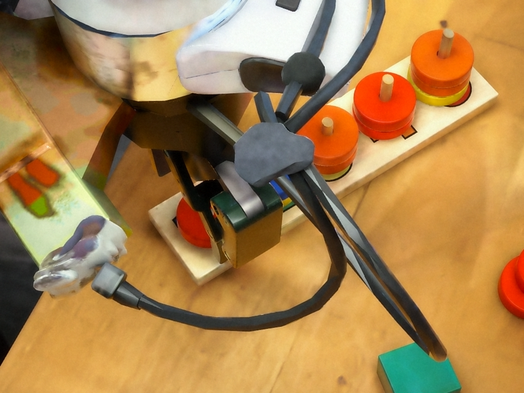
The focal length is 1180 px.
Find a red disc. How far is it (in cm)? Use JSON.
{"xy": [402, 106], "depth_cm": 68.1}
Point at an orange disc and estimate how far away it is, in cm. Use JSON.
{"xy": [464, 53], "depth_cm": 68.5}
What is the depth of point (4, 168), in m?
0.475
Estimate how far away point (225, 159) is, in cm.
55.1
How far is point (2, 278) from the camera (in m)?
1.640
